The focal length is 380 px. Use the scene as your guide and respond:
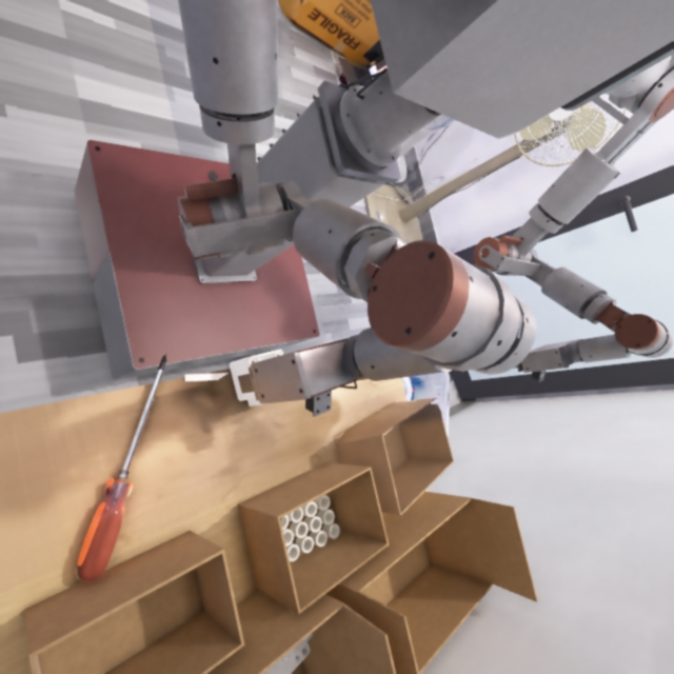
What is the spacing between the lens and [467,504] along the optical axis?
2.112 feet

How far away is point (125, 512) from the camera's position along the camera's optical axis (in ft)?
1.42

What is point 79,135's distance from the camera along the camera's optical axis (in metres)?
1.21

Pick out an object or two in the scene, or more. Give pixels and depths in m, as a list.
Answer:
- small cardboard box [416,431]: 0.708 m
- beige pedestal fan [586,127]: 1.383 m
- screwdriver [87,569]: 0.384 m

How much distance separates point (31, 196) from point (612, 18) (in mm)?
1356

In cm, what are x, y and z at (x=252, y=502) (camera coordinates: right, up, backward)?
(-11.2, -21.9, -50.7)

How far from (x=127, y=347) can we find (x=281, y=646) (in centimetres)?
74.6

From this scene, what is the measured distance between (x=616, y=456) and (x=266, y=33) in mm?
1254

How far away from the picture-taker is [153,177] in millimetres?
1027

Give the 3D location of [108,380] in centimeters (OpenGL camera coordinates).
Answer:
(-67.4, -12.9, -113.7)

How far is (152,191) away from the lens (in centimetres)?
101.8

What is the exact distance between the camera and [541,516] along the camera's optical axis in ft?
2.77

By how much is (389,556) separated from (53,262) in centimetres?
117.5

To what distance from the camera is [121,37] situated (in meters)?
1.36

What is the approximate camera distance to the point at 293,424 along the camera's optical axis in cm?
59.5

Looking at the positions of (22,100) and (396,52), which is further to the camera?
(22,100)

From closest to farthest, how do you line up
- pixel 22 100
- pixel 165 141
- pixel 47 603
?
pixel 47 603 → pixel 22 100 → pixel 165 141
